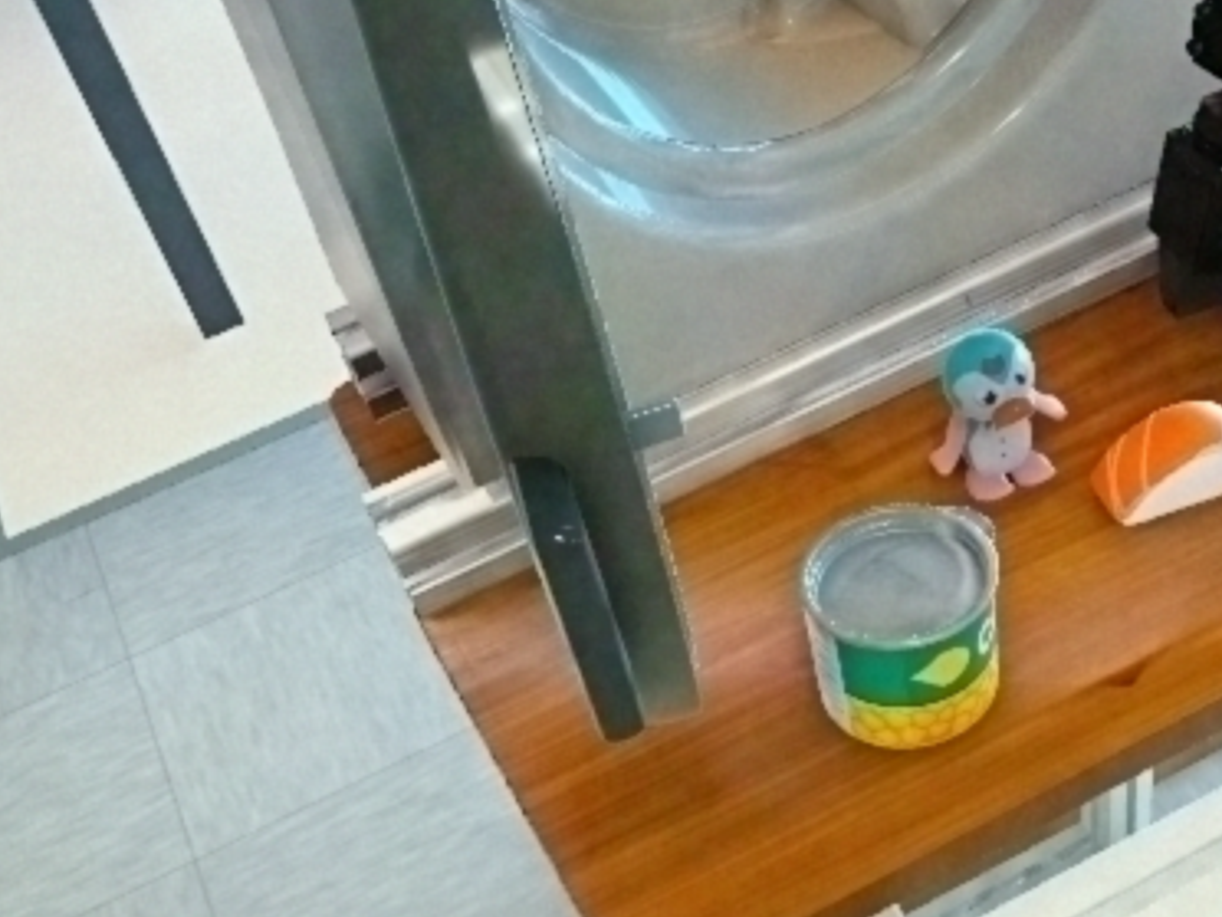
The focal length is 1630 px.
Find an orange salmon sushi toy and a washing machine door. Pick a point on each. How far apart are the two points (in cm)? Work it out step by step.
Orange salmon sushi toy: at (1203, 468), depth ≈ 59.7 cm
Washing machine door: at (550, 369), depth ≈ 29.4 cm
Gap in the image plane ≈ 20.8 cm
Depth gap = 59.7 - 29.4 = 30.3 cm
Distance = √(gap in the image plane² + depth gap²) = √(20.8² + 30.3²) = 36.8 cm
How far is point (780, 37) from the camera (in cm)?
67.8
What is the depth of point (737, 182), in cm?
61.8
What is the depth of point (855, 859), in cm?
53.4
